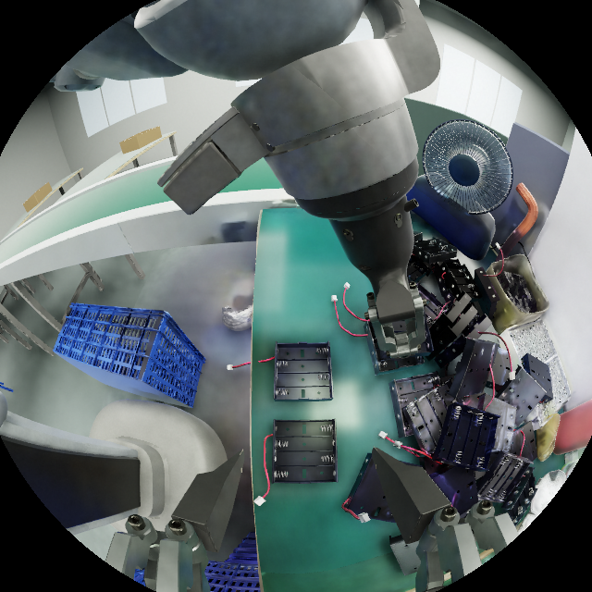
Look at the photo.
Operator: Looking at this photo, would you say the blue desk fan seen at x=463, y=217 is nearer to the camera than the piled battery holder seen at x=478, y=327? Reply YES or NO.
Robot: NO
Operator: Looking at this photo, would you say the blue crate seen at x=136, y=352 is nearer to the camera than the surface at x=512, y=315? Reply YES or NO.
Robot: NO
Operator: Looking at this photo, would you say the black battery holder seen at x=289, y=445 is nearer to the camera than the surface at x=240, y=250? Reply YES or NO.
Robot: YES
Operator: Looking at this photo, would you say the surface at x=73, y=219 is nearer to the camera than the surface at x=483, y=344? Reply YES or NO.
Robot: NO
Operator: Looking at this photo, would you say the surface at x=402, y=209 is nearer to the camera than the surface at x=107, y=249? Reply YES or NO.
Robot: YES
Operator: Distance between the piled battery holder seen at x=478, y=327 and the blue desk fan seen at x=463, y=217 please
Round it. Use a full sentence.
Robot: The segment joining the piled battery holder seen at x=478, y=327 and the blue desk fan seen at x=463, y=217 has a length of 0.26 metres.
